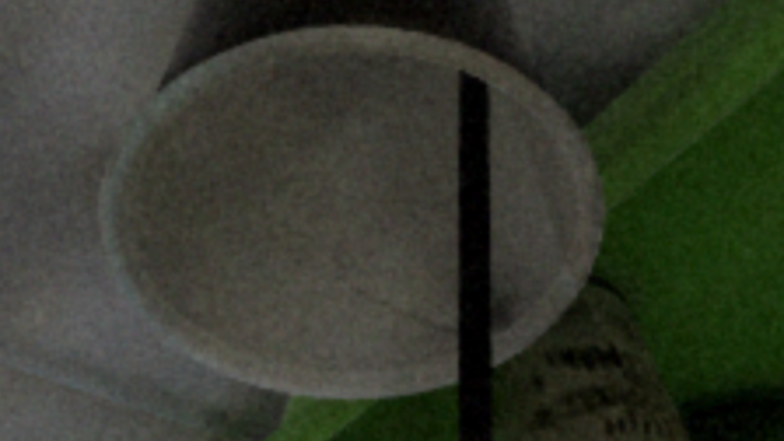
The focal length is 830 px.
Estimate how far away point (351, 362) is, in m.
0.14
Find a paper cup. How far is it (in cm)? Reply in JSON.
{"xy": [344, 82], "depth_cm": 19.0}
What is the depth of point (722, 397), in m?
0.31
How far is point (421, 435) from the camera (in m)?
0.30
